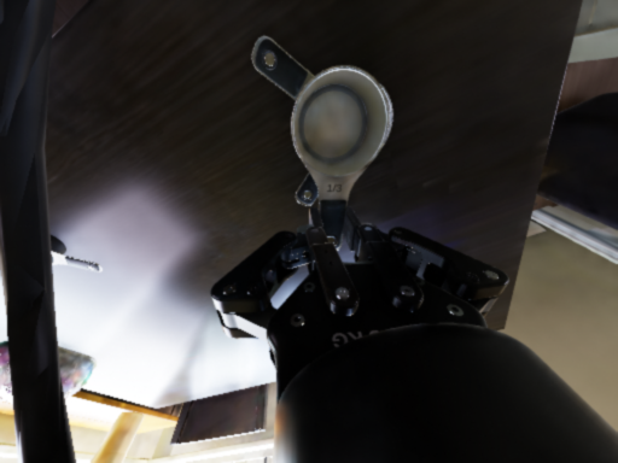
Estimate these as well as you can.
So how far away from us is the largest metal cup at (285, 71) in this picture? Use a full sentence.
Seen from the camera, the largest metal cup at (285, 71) lies at a depth of 7 inches.
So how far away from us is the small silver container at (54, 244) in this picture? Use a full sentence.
Seen from the camera, the small silver container at (54, 244) lies at a depth of 13 inches.
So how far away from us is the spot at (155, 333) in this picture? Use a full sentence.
Seen from the camera, the spot at (155, 333) lies at a depth of 20 inches.
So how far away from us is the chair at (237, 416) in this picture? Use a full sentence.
Seen from the camera, the chair at (237, 416) lies at a depth of 30 inches.
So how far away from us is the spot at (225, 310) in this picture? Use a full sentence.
Seen from the camera, the spot at (225, 310) lies at a depth of 3 inches.
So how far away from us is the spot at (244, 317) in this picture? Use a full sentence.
Seen from the camera, the spot at (244, 317) lies at a depth of 3 inches.
